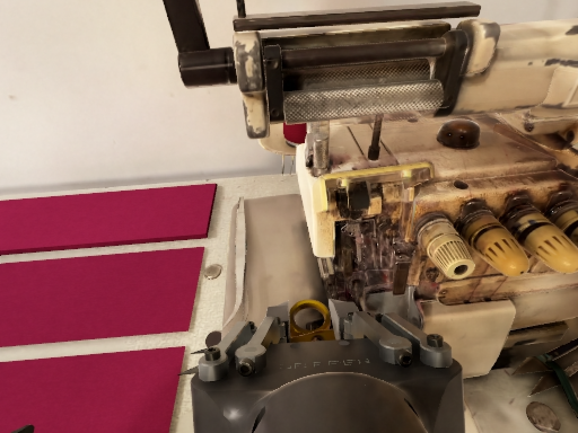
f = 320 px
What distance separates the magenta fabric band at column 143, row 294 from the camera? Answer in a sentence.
The camera sees the magenta fabric band at column 143, row 294 at a depth of 364 millimetres.
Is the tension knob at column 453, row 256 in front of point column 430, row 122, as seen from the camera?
yes
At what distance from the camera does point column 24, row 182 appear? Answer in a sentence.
The depth of point column 24, row 182 is 595 millimetres.
